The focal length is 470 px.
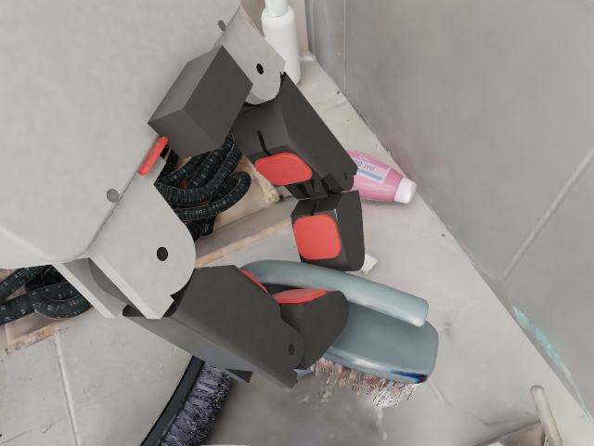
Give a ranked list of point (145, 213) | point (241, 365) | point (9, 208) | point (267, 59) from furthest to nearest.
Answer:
point (267, 59), point (241, 365), point (145, 213), point (9, 208)

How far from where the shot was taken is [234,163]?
69.6 centimetres

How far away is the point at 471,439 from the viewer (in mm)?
449

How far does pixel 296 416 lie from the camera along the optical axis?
473 mm

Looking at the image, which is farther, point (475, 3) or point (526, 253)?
point (526, 253)

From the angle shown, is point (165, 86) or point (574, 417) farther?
point (574, 417)

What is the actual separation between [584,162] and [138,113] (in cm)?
29.3

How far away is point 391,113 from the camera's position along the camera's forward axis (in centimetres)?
57.1

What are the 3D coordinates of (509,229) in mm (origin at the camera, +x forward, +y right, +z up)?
(440, 199, -6)

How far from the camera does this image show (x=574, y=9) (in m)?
0.280

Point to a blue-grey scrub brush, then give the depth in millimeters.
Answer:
(386, 356), 311 millimeters

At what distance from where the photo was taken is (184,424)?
437mm

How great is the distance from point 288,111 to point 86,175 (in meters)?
0.134

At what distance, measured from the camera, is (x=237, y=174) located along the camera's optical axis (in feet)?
2.210

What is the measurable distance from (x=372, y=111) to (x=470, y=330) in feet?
0.982

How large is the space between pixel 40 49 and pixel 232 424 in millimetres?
411

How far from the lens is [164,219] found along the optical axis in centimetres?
19.6

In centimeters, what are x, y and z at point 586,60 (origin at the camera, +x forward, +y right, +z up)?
(28.7, 17.7, 9.9)
